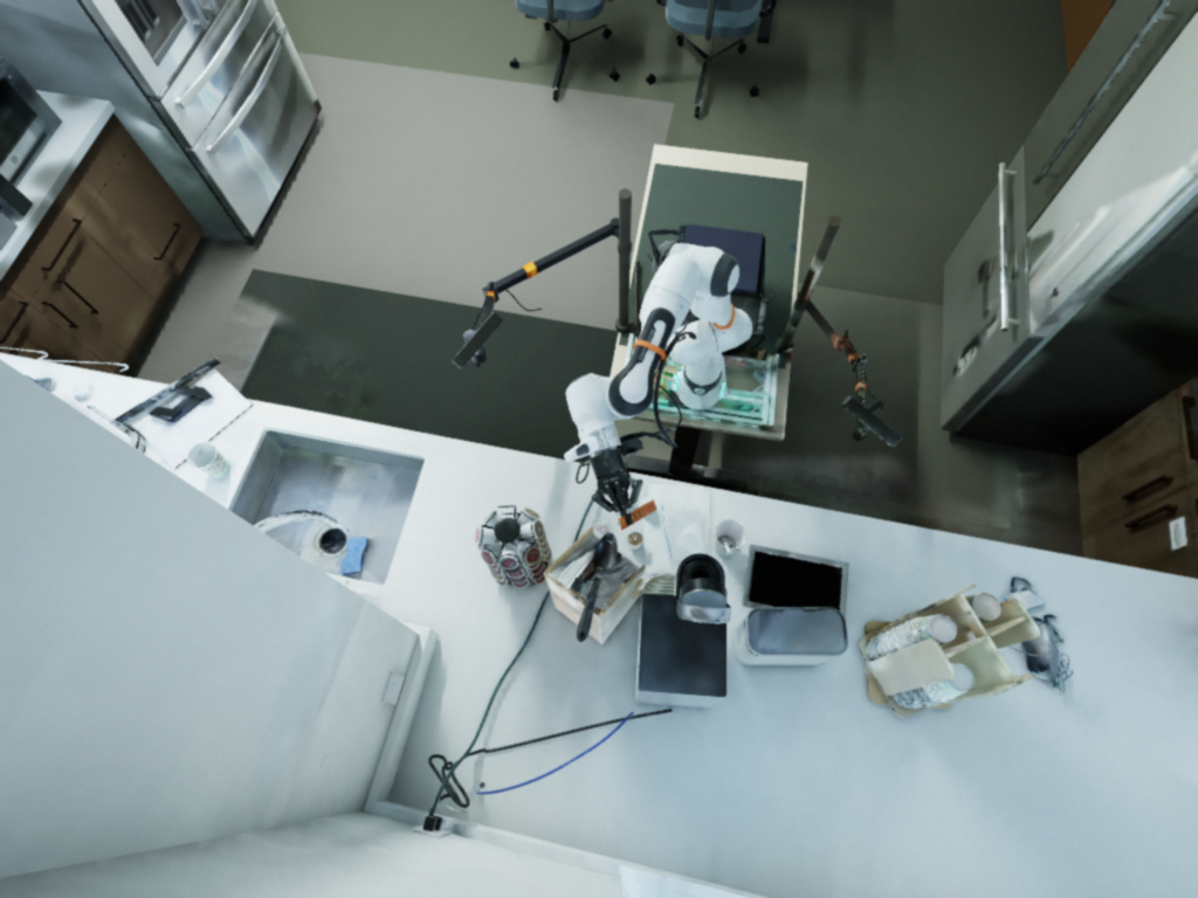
(1) Depth estimate for the wooden utensil organizer at [617, 608], please. Tell me briefly.
Solution: The wooden utensil organizer at [617, 608] sits about 1.77 m away.
(2) Teleop here, how wide is the coffee machine at [681, 603] so I can set the jaws? Tell me briefly.
Solution: 0.20 m
(3) Estimate how far from the lens the bin at [814, 628] is. Tell me briefly.
Solution: Maybe 1.78 m.
(4) What length does the coffee machine at [681, 603] have? Tell me briefly.
Solution: Roughly 0.39 m at its longest.
